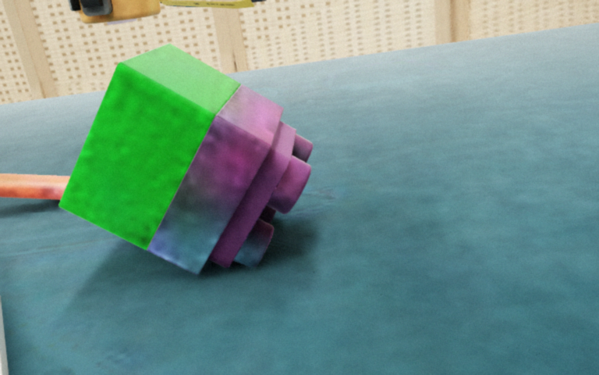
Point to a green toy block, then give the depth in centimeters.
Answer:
(105, 192), 18.8 centimeters

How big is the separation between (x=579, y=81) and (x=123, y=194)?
1.241 ft

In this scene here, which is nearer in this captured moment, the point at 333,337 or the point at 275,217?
the point at 333,337

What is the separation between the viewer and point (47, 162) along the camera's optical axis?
39.5cm

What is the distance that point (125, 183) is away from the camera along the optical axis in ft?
0.61

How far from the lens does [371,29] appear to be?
1.10m

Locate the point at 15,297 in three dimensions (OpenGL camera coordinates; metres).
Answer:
(-0.113, -0.044, -0.205)

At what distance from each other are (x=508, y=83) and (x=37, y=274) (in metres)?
0.39

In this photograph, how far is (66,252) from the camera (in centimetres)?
23.8

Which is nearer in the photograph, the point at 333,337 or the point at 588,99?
the point at 333,337

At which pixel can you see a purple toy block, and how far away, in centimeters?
(236, 163), 18.2 centimeters

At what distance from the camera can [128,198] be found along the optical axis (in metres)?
0.19

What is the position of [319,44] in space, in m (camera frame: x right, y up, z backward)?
(0.045, 0.323, -1.170)

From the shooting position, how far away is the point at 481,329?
0.496 ft

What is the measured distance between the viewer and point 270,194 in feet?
0.62

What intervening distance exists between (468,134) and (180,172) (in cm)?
20.6

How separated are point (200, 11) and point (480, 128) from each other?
3.449ft

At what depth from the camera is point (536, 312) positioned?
155 mm

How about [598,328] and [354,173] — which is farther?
[354,173]
